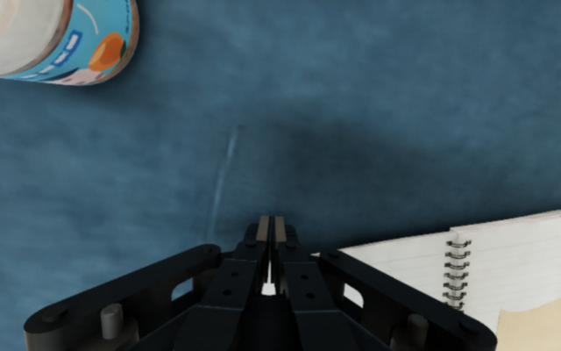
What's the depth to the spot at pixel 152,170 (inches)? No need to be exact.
6 inches

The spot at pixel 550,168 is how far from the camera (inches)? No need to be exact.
7 inches

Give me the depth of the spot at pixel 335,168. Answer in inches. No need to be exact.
6 inches

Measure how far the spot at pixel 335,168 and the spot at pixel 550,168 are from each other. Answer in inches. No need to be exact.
6 inches

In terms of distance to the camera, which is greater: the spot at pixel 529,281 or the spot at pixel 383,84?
the spot at pixel 529,281

